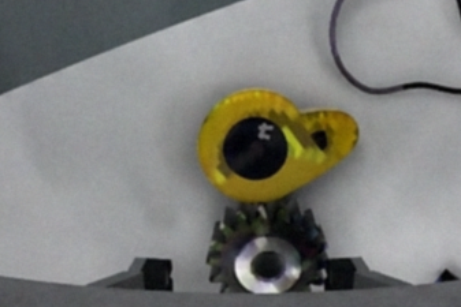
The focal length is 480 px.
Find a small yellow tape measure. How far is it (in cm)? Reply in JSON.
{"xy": [266, 161], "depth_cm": 18.8}
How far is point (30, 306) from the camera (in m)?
0.12
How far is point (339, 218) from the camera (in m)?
0.21
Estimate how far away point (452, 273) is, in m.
0.20
